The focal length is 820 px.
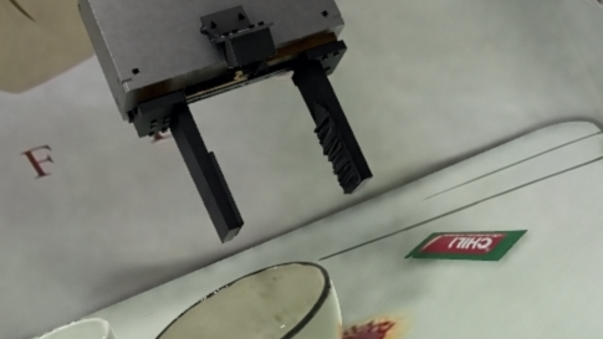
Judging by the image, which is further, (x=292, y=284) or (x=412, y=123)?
(x=412, y=123)

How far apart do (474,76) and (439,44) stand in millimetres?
40

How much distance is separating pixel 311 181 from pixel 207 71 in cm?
24.3

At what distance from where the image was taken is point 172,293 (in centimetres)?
71.8

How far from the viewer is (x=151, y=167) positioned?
69.9cm

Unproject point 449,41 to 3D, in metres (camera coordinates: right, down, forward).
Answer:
(0.115, -0.100, 0.643)

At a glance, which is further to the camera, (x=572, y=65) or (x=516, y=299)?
(x=572, y=65)

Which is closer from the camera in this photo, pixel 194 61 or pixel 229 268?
pixel 194 61

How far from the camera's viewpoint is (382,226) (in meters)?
0.634

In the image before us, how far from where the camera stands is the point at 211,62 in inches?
18.36

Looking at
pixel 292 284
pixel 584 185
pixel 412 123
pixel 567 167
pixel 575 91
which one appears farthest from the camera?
pixel 412 123

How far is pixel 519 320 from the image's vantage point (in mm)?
428

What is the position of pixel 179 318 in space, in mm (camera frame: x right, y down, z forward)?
(-72, 88, 482)

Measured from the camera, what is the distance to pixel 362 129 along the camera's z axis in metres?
0.670

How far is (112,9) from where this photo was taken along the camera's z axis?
1.519ft

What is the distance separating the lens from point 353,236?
643 mm

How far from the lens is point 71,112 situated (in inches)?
26.93

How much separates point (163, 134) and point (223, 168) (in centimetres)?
5.9

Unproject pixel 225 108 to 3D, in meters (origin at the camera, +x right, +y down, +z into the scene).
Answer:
(-0.063, -0.050, 0.669)

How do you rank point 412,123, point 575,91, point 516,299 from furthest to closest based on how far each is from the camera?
point 412,123, point 575,91, point 516,299

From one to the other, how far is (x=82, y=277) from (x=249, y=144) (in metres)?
0.218

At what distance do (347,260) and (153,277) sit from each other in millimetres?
235

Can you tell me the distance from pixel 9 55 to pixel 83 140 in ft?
0.314
